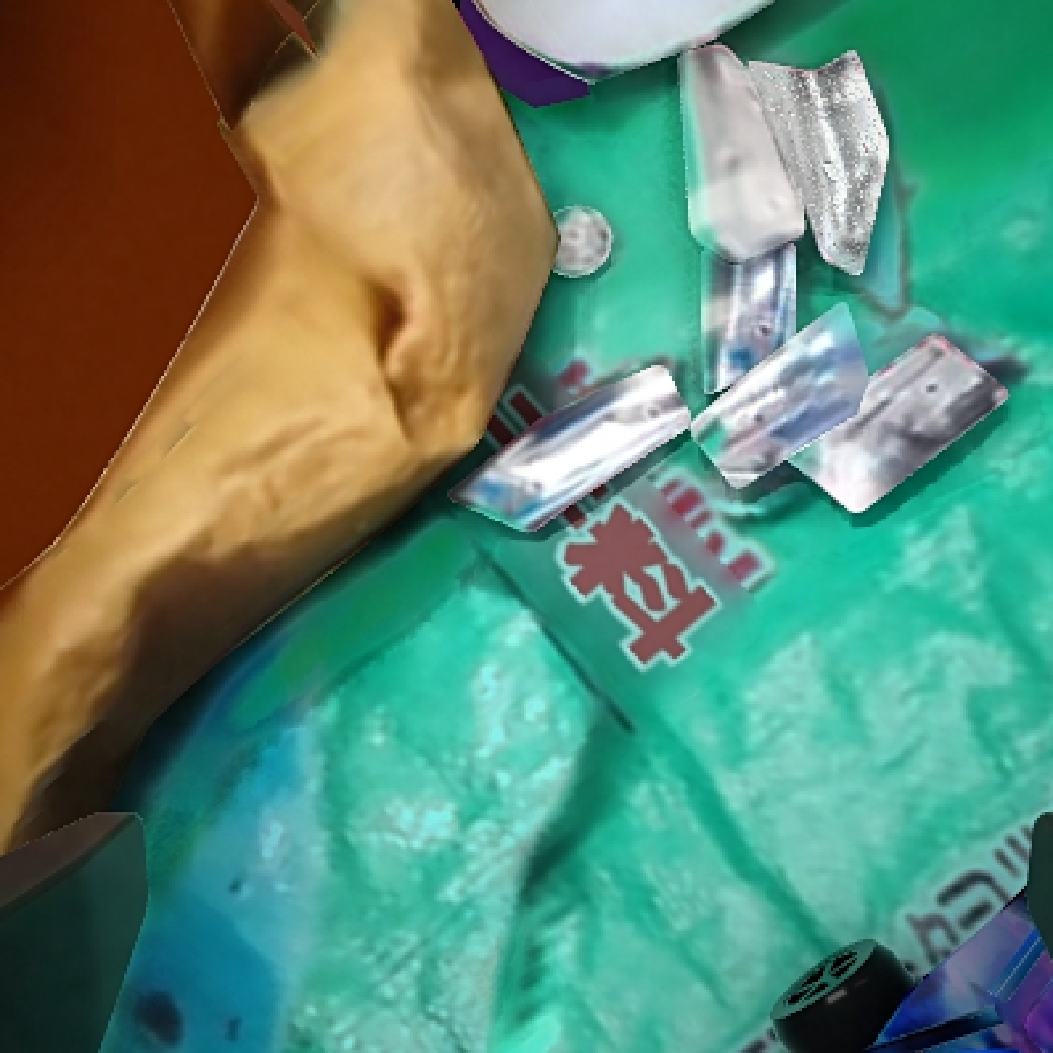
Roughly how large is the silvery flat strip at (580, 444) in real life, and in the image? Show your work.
Actual span ≈ 5.6 cm
Opposite edges: (480, 512), (672, 383)
Apparent span = √((672 − 480)² + (512 − 383)²) = 231 px
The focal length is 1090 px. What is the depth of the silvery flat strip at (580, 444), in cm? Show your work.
Distance = focal length × actual span ÷ apparent span = 1090 × 5.6 ÷ 231 = 26.4 cm
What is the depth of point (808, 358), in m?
0.250
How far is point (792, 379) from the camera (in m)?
0.249
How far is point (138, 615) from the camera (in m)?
0.220
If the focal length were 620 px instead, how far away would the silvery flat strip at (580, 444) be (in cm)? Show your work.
Distance = focal length × actual span ÷ apparent span = 620 × 5.6 ÷ 231 = 15.0 cm
